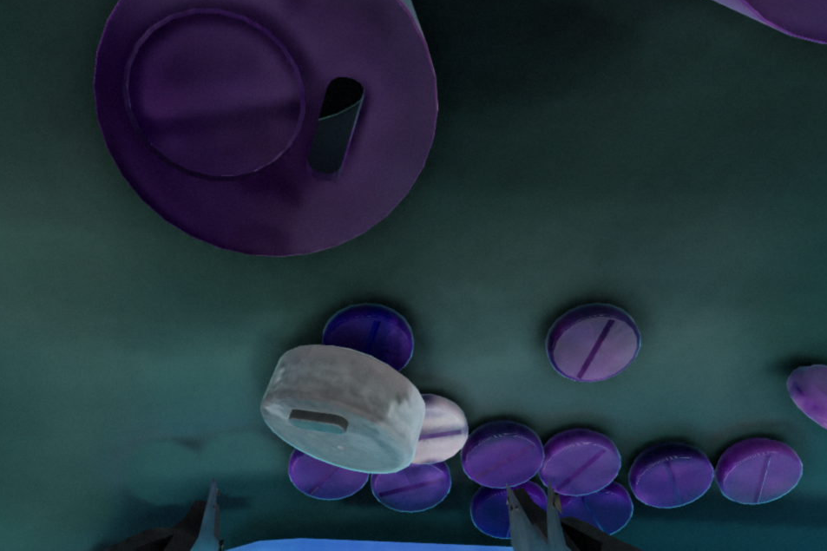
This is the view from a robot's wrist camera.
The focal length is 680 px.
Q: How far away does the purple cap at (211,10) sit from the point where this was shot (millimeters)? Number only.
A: 51
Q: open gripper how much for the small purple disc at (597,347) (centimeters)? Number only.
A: 1.3
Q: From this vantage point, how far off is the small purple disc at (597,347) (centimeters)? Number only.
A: 9.9
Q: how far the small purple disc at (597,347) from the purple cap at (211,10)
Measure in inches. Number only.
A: 3.0
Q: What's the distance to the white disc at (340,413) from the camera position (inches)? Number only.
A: 3.5
